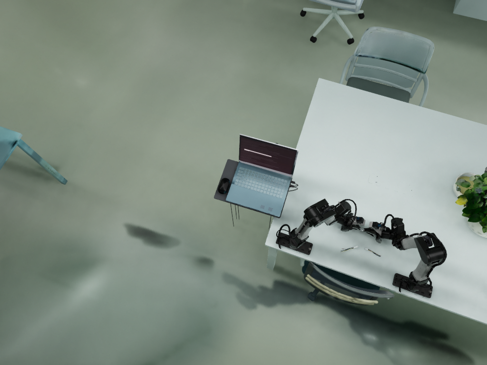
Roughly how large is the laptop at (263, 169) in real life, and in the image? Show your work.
Actual size ≈ 38.5 cm
Endpoints: (253, 209), (271, 142)
Apparent size = √((271 - 253)² + (209 - 142)²) = 69 px
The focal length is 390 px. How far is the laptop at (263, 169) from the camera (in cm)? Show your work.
Depth = focal length · actual size / apparent size = 390 · 38.5 / 69 = 217.6 cm
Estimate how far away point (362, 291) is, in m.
1.915
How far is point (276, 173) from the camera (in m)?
2.183
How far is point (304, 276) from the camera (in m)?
2.365
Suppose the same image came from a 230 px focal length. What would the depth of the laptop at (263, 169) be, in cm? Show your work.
Depth = focal length · actual size / apparent size = 230 · 38.5 / 69 = 128.3 cm
